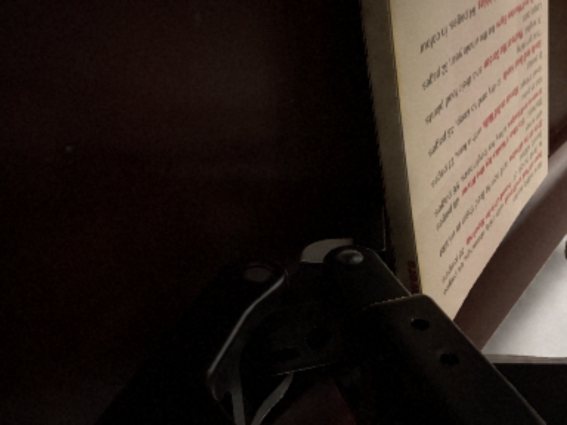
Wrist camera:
| L/R offset from the gripper to point [476, 14] | right 0.1 centimetres |
| hand-cam up/down offset from the tool axis to point [476, 14] | up 5.1 centimetres |
